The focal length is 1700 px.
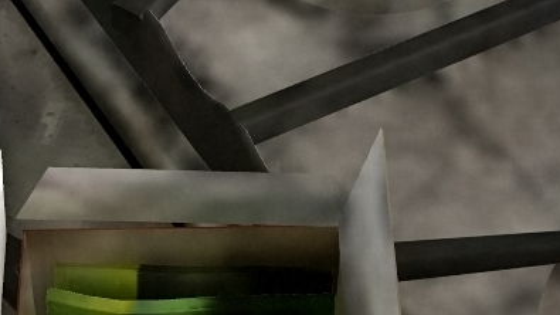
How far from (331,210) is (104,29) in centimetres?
18.8

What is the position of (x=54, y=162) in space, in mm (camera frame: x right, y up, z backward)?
(-71, -2, -534)

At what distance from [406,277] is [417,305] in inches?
3.34

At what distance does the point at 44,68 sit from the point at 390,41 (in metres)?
0.134

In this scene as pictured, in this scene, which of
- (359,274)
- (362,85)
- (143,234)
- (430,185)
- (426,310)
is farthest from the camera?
(430,185)

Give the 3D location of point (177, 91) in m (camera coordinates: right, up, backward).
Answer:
(-0.030, 0.020, -0.506)

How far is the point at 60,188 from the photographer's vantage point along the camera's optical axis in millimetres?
359

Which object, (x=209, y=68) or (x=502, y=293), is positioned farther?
(x=209, y=68)

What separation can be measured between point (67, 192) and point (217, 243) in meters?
0.038

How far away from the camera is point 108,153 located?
21.16 inches

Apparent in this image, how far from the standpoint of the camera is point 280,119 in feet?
1.613

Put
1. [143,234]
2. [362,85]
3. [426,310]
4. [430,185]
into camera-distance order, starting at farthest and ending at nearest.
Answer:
[430,185]
[426,310]
[362,85]
[143,234]

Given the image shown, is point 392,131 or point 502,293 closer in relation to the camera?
point 502,293

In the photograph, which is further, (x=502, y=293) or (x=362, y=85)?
(x=502, y=293)

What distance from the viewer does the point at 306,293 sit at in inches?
15.08

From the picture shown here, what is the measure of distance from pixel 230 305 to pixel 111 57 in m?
0.198

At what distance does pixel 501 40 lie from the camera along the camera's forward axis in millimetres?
524

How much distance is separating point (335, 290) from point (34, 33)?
0.714 feet

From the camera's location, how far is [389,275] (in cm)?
32.7

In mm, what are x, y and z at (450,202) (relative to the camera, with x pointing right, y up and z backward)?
(57, -15, -571)

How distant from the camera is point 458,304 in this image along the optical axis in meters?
0.541

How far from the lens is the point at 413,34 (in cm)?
62.7

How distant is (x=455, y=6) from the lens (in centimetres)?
63.9
